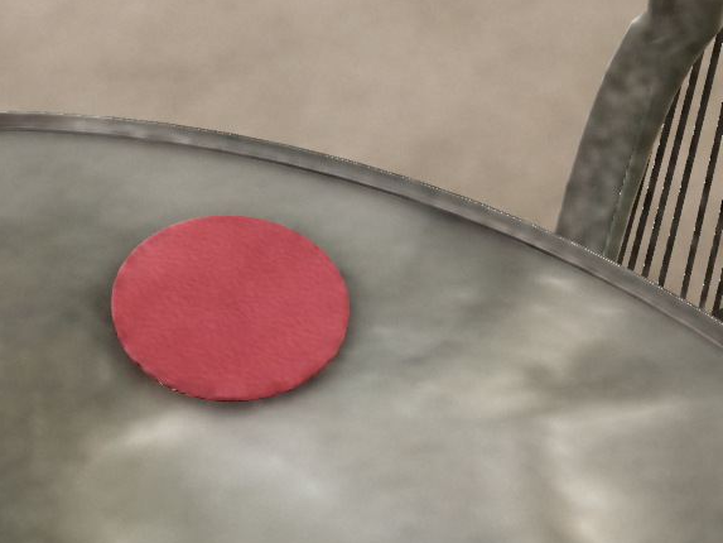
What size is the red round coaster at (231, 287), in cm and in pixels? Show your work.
True span ≈ 8.8 cm
Edge pixels: (111, 308), (349, 308)
Span in pixels = 349 − 111 = 238 px
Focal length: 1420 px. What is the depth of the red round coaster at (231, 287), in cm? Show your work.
Distance = focal length × true span / span in pixels = 1420 × 8.8 / 238 = 52.5 cm
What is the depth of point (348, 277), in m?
0.547
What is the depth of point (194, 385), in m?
0.497
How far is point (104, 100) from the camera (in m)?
1.683
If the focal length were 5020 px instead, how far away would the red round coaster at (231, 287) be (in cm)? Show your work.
Distance = focal length × true span / span in pixels = 5020 × 8.8 / 238 = 185.6 cm
